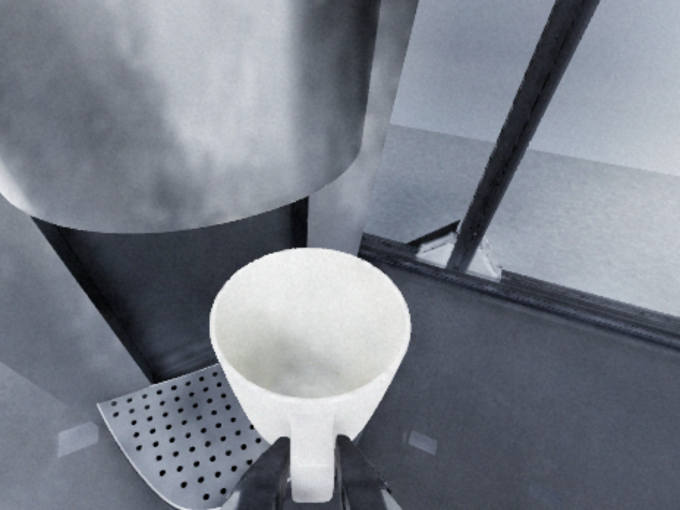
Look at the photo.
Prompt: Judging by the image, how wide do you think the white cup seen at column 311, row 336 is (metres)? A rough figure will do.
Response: 0.07 metres.

